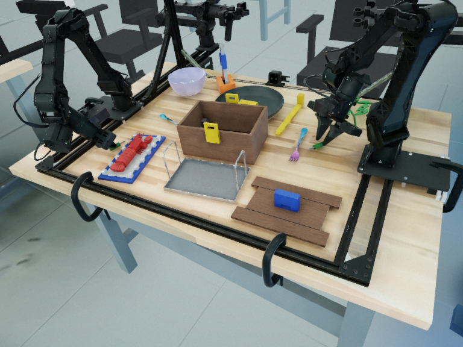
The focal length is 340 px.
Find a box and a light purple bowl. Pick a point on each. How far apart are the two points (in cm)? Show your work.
Box: at (229, 120), depth ~ 110.2 cm
Light purple bowl: at (199, 77), depth ~ 138.8 cm
Gap across the image ~ 25.5 cm
Depth gap = 138.8 - 110.2 = 28.6 cm
Distance = sqrt(gap across the image**2 + depth gap**2) = sqrt(25.5**2 + 28.6**2) = 38.3 cm
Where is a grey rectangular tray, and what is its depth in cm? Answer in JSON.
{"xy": [217, 185], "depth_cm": 93.2}
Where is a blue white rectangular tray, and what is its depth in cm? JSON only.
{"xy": [153, 146], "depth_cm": 108.8}
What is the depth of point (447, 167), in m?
0.85
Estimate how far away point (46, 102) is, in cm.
87.4
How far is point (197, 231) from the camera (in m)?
0.82
